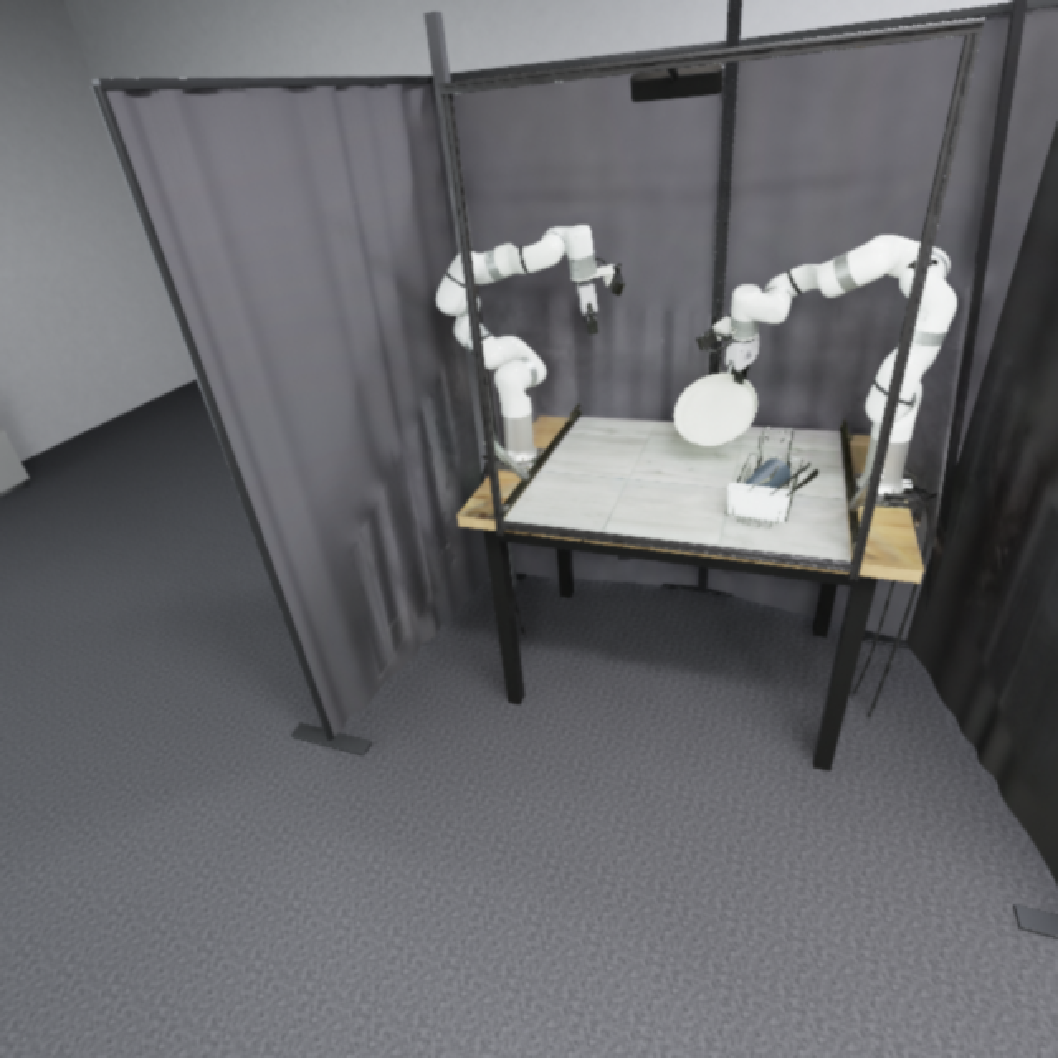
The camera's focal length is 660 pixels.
Tell me how far into the scene the white cutlery holder at x=776, y=503 sits, measured from the camera. Tell me briefly.
Answer: The white cutlery holder at x=776, y=503 lies at roughly 5.6ft from the camera.
need width of the white plate at x=726, y=415
Tell me briefly.
Answer: The real width of the white plate at x=726, y=415 is roughly 0.8ft.
Please tell me the depth of the white plate at x=726, y=415 as seen from the camera. Tell me briefly.
Answer: The depth of the white plate at x=726, y=415 is 6.6ft.
